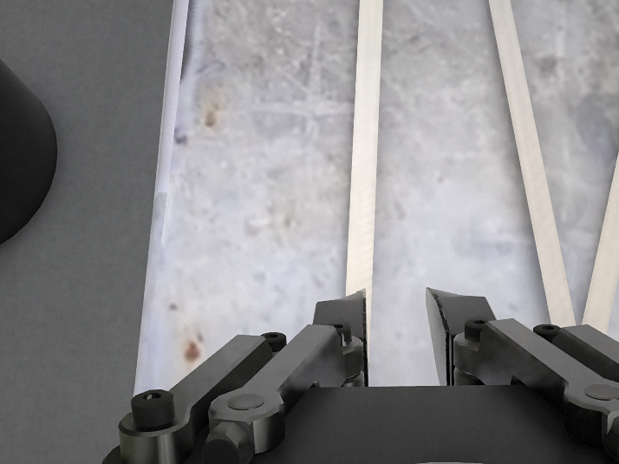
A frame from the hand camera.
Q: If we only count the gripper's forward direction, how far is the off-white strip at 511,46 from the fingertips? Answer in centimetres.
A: 6.0 centimetres.
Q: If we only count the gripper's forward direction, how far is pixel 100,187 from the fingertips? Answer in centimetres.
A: 28.8 centimetres.
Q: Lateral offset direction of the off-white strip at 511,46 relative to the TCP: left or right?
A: Confirmed: right.
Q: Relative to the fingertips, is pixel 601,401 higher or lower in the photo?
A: In the photo, pixel 601,401 appears lower than the fingertips.
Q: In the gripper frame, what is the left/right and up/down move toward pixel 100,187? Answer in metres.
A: The gripper should go 0.173 metres to the left and 0.019 metres down.
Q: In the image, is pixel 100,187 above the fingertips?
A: Yes.
